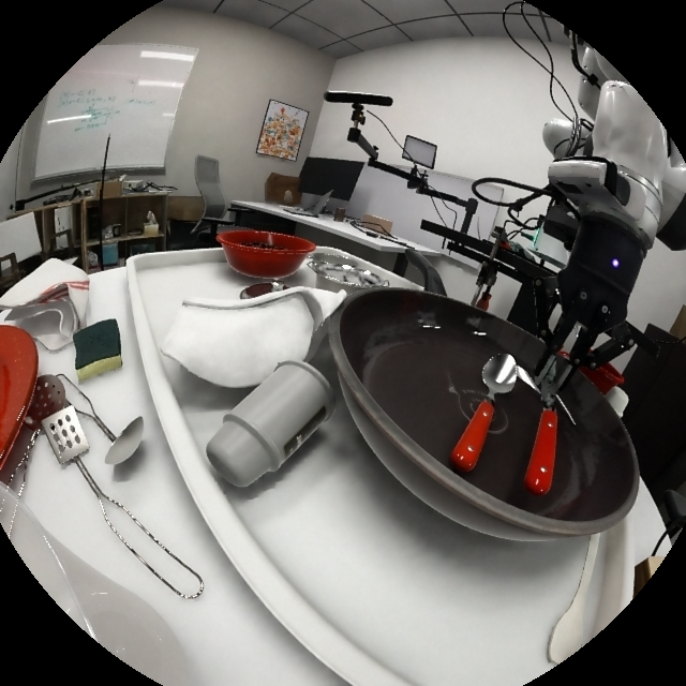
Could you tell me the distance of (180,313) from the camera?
0.175m

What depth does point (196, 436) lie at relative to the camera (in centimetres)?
13.6

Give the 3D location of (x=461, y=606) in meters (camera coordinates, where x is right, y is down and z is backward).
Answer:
(0.059, 0.130, -0.076)

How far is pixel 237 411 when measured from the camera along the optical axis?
0.395ft

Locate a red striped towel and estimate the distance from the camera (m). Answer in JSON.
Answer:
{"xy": [60, 301], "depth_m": 0.168}

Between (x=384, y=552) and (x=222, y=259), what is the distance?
1.528 ft

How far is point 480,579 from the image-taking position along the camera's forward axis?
0.089 meters

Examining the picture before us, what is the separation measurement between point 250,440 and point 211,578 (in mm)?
73

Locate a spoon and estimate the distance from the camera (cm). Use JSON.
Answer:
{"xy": [465, 452], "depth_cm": 15.5}

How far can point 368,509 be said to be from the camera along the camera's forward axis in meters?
0.125

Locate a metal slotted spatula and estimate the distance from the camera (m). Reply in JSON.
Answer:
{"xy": [62, 442], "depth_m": 0.089}

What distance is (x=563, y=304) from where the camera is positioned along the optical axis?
190mm

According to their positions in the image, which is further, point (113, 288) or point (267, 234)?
point (267, 234)

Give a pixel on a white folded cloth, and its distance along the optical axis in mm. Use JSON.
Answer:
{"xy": [271, 318], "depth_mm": 191}

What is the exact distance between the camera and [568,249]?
8.97 inches

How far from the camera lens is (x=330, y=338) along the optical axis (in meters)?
0.160

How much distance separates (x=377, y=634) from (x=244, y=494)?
9.6cm

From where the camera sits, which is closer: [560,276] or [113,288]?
[560,276]

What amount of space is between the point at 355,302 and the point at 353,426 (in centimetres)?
10.9

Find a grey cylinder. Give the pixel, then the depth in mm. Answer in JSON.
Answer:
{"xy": [240, 442], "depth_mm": 108}

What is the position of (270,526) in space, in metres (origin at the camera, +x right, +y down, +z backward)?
(-0.035, 0.089, -0.105)

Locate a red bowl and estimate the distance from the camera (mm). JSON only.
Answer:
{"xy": [236, 257], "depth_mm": 348}

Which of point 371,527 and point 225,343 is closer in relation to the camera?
point 371,527
